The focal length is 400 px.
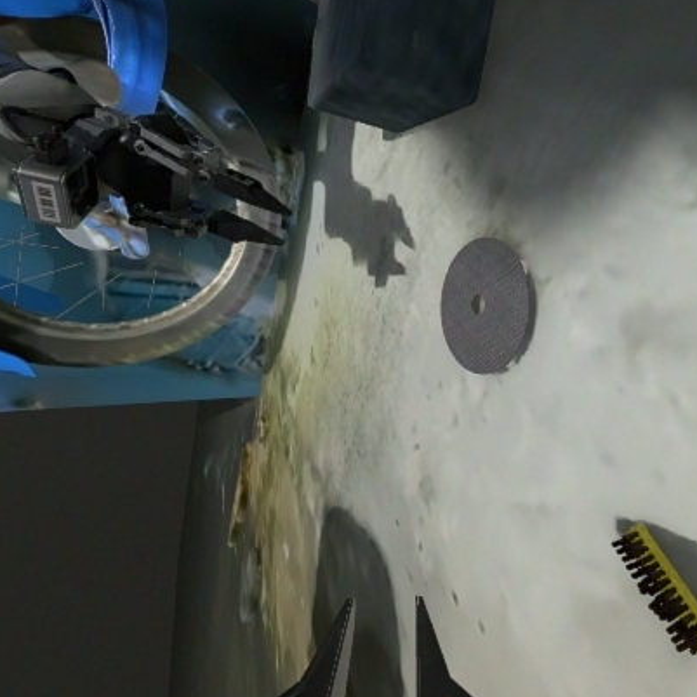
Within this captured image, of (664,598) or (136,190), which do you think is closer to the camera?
(664,598)

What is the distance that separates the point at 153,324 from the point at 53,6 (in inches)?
19.43

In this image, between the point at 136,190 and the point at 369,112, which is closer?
the point at 136,190

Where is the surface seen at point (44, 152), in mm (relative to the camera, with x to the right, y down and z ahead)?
(-180, -125, 255)

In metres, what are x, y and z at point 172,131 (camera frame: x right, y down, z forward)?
(-0.129, -0.169, 0.297)

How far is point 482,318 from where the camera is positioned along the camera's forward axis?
0.288 meters

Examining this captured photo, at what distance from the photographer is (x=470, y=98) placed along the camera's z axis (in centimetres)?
28.9

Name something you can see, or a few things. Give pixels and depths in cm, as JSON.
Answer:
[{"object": "grey grinding disc", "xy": [499, 289], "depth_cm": 26.8}, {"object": "yellow brush", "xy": [647, 551], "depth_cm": 18.8}]

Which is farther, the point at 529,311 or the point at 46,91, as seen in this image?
the point at 46,91

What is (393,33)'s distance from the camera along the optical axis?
253mm

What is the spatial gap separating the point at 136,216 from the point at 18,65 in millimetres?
136

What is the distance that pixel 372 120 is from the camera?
0.392 meters

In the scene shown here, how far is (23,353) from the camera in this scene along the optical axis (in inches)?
29.30

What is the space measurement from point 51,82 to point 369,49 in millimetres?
234

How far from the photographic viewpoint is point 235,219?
13.01 inches

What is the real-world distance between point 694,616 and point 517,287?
6.94 inches

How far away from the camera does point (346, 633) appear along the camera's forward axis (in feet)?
0.371

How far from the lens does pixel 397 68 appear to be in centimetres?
26.4
